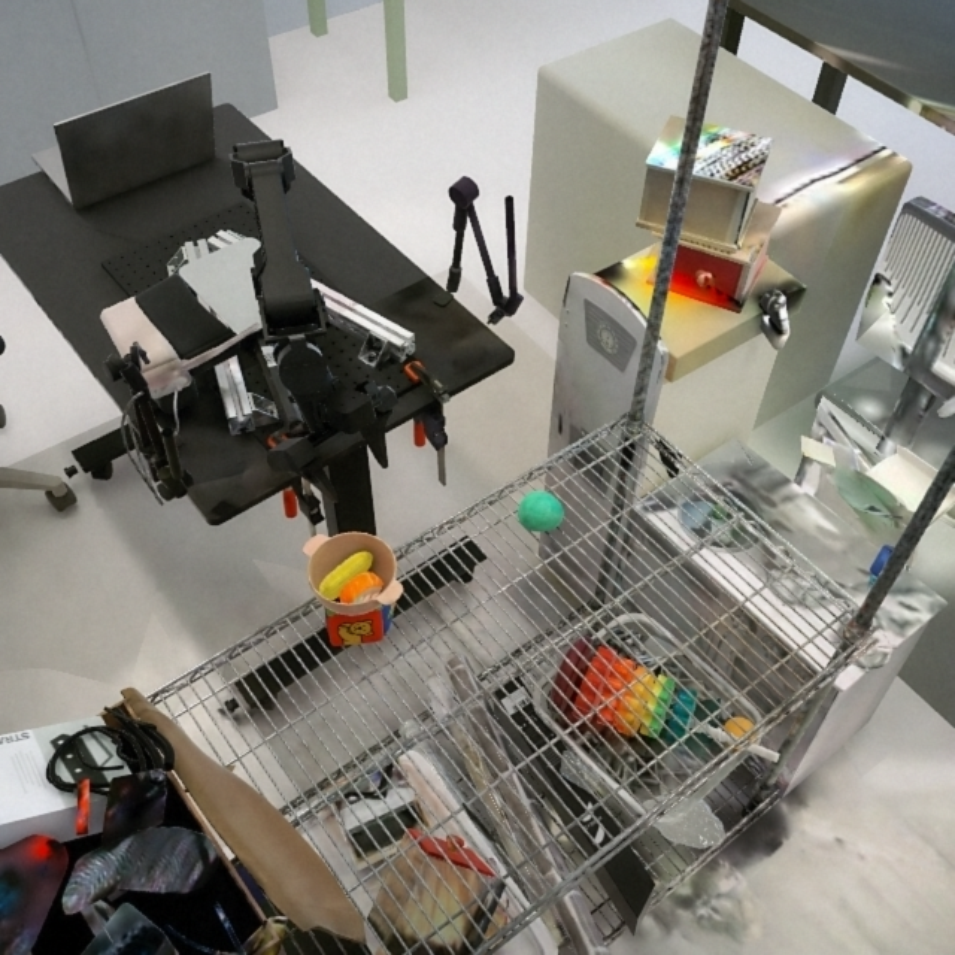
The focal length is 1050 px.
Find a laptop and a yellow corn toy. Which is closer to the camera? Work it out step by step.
Laptop: pixel (154, 133), depth ≈ 201.5 cm
Yellow corn toy: pixel (333, 581), depth ≈ 142.1 cm
Compare the depths: 142.1 < 201.5
Closer to the camera: yellow corn toy
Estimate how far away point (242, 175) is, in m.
1.377
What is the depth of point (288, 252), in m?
1.316
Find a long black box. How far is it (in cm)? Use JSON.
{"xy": [631, 878], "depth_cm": 174.4}
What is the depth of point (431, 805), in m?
1.772
